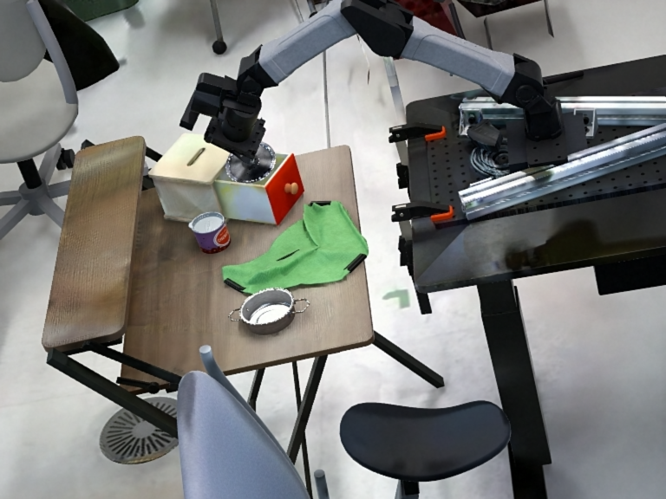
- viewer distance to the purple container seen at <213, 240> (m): 2.67
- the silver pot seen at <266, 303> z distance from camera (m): 2.52
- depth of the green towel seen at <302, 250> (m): 2.60
